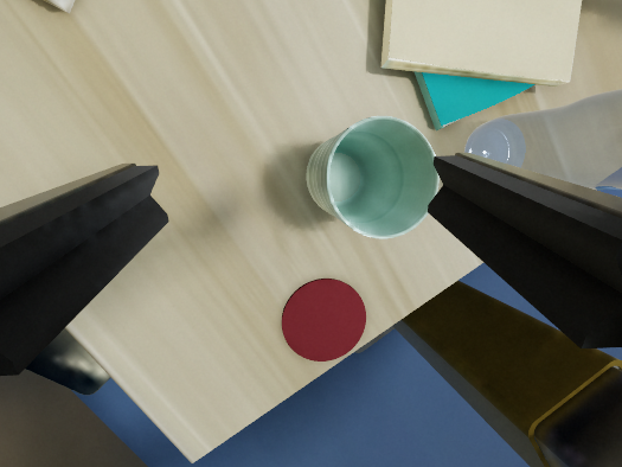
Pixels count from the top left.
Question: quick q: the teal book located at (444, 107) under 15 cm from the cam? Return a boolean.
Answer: False

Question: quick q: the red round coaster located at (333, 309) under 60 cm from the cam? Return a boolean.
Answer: True

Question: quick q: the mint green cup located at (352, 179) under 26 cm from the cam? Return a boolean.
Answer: False

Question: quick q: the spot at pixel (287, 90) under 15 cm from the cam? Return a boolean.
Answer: False

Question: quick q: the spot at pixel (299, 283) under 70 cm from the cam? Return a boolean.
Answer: True

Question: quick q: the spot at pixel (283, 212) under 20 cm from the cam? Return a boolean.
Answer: False

